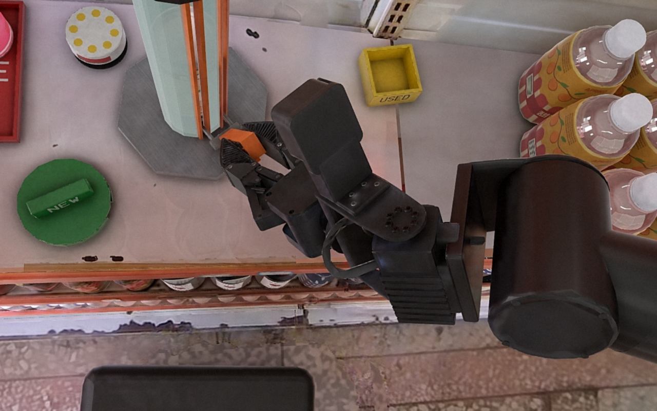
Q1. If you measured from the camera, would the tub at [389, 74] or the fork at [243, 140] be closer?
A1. The fork.

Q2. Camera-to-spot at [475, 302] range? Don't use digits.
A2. Forty-one centimetres.

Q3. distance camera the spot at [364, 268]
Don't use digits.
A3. Forty-one centimetres.

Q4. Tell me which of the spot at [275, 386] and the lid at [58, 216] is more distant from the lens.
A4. The spot at [275, 386].

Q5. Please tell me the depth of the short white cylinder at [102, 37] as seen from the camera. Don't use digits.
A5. Sixty-four centimetres.

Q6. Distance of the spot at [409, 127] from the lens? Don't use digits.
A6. Seventy-two centimetres.

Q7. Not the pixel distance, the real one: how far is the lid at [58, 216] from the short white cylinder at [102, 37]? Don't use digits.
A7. Twenty centimetres.

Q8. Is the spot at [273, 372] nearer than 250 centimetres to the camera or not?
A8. Yes.

